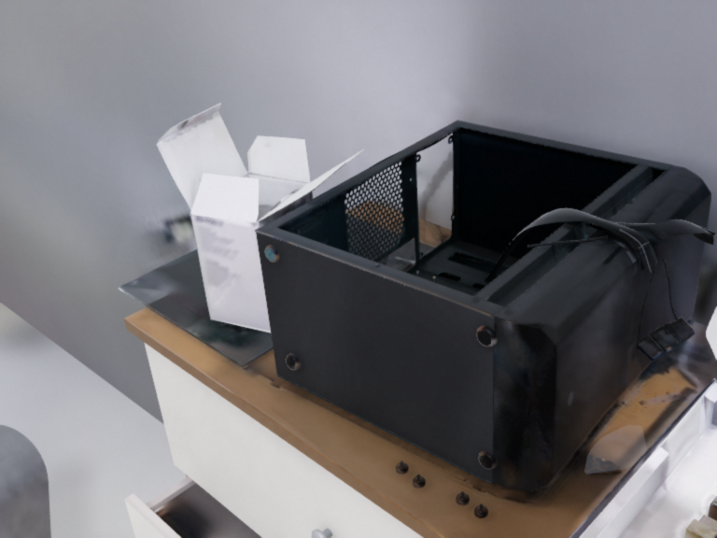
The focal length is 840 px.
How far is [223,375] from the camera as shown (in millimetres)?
922

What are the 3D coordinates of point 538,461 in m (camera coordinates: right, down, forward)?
(0.151, 0.162, 0.703)

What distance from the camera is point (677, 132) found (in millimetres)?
885

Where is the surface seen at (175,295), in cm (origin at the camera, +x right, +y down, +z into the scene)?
(-23.3, 3.4, 106.8)

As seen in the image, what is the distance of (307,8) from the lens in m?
1.21

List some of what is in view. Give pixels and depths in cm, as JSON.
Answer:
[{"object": "small translucent bag", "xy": [605, 460], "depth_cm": 75.8}, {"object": "dark case side panel", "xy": [178, 295], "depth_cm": 106.7}, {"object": "white open carton", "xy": [217, 211], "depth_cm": 92.7}, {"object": "black pc case", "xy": [536, 293], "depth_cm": 67.6}]

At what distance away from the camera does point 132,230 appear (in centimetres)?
193.2

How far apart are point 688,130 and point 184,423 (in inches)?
27.32

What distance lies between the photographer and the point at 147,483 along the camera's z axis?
2.10 m

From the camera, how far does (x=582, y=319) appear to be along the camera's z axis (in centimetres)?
66.4

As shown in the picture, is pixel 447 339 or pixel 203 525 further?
pixel 203 525

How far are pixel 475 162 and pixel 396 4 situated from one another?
0.24 m

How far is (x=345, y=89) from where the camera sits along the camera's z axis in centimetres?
122.2

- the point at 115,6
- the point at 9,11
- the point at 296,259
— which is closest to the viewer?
the point at 296,259

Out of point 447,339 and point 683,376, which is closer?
point 447,339

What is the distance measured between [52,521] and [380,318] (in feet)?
5.20

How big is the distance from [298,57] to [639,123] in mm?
558

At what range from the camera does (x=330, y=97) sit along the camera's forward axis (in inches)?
49.33
